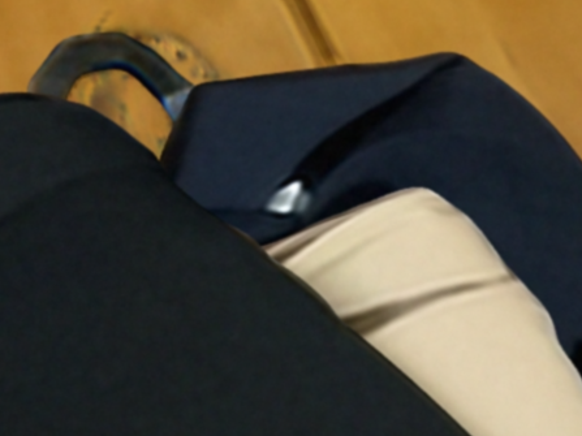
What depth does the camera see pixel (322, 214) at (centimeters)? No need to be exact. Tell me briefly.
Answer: About 29 cm.
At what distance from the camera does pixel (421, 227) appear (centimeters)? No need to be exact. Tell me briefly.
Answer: It's 25 cm away.
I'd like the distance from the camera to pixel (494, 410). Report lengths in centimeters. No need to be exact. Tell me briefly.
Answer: It's about 23 cm away.
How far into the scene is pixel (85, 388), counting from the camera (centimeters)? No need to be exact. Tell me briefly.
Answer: The depth is 22 cm.
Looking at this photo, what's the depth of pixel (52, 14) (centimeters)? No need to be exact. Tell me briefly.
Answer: I'd estimate 36 cm.
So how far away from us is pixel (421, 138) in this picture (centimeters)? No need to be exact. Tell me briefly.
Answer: Looks like 30 cm.
